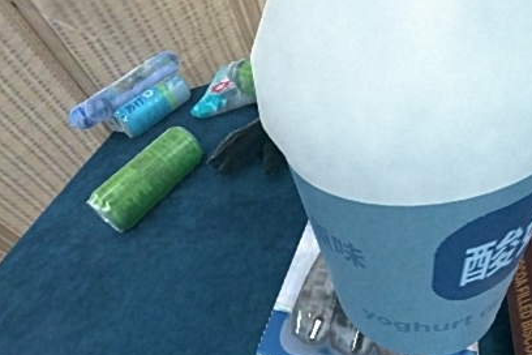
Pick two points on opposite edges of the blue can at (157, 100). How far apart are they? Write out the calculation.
Physical size ≈ 14.8 cm
Edges: (120, 127), (185, 81)
Apparent size = √((185 − 120)² + (127 − 81)²) = 80 px
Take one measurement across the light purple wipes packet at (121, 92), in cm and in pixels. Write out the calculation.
Physical size ≈ 23.2 cm
Edges: (70, 126), (178, 56)
Apparent size = √((178 − 70)² + (126 − 56)²) = 129 px
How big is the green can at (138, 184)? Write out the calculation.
Physical size ≈ 14.3 cm
Edges: (102, 217), (194, 137)
Apparent size = √((194 − 102)² + (217 − 137)²) = 122 px
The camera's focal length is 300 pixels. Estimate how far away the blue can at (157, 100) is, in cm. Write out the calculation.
Distance = focal length × physical size ÷ apparent size = 300 × 14.8 ÷ 80 = 55.5 cm
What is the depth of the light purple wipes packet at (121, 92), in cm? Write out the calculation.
Distance = focal length × physical size ÷ apparent size = 300 × 23.2 ÷ 129 = 54.0 cm
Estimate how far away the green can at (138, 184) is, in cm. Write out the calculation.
Distance = focal length × physical size ÷ apparent size = 300 × 14.3 ÷ 122 = 35.2 cm
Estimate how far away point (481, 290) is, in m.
0.079
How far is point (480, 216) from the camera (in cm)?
5.6
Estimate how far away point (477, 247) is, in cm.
6.4
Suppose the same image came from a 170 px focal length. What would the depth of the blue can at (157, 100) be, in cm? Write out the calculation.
Distance = focal length × physical size ÷ apparent size = 170 × 14.8 ÷ 80 = 31.4 cm
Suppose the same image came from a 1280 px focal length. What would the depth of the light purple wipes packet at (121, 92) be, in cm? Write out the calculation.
Distance = focal length × physical size ÷ apparent size = 1280 × 23.2 ÷ 129 = 230.2 cm
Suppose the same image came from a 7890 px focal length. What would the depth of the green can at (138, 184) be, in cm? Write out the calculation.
Distance = focal length × physical size ÷ apparent size = 7890 × 14.3 ÷ 122 = 924.8 cm
